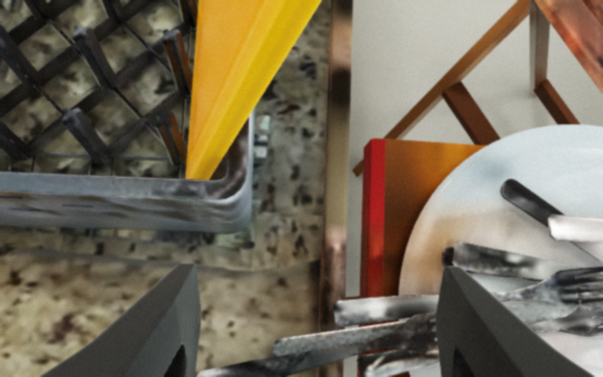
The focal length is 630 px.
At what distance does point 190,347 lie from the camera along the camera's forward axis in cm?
11.1

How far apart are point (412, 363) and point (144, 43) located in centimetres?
28.8

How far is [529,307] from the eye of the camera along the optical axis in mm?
405

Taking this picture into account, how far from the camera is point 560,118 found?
1.331 metres

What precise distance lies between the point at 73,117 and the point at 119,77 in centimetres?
9.4

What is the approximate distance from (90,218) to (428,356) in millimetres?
231

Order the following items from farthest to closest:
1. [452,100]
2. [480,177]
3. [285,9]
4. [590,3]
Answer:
[452,100] > [590,3] > [480,177] > [285,9]

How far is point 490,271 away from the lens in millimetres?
412

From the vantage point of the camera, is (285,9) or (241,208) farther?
(241,208)

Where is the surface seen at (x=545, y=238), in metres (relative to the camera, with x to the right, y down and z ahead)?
(0.165, 0.034, 0.427)

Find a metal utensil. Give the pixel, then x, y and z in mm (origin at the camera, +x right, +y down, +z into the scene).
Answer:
(421, 326), at (77, 88, 404)

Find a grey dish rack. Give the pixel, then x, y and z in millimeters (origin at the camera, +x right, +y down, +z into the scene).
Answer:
(171, 194), at (-71, 3, 341)

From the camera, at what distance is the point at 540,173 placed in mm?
437

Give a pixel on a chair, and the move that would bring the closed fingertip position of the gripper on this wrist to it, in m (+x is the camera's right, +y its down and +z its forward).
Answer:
[568,18], offset (0.326, -0.229, 0.660)

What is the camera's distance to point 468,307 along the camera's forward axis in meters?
0.096

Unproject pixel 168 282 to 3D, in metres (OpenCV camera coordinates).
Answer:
(-0.022, 0.015, 0.104)

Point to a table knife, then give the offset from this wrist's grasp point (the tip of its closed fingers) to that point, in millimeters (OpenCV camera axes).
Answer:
[508, 189], offset (137, -18, 309)

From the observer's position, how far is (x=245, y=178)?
346mm

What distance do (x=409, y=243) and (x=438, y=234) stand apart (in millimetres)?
21

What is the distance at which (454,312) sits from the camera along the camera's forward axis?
0.105 metres

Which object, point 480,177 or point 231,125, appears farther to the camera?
point 480,177
